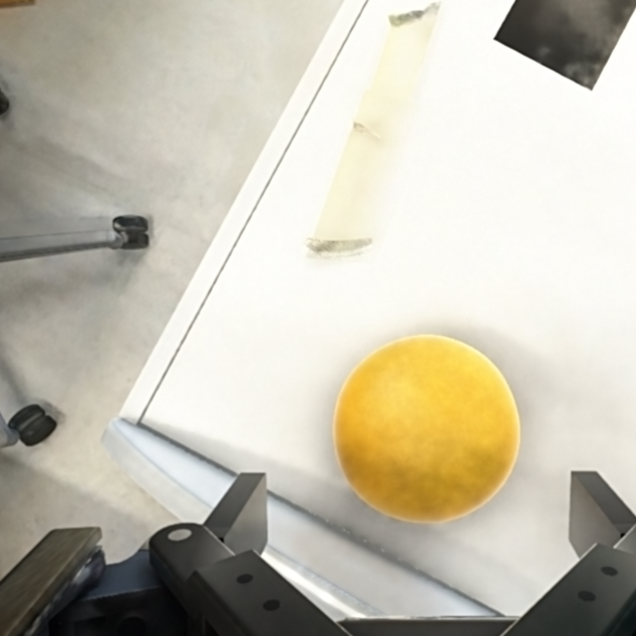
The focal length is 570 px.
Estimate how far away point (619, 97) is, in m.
0.245
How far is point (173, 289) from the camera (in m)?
1.073
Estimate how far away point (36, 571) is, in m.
0.101
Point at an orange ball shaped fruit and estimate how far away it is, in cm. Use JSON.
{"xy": [426, 433], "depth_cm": 16.8}
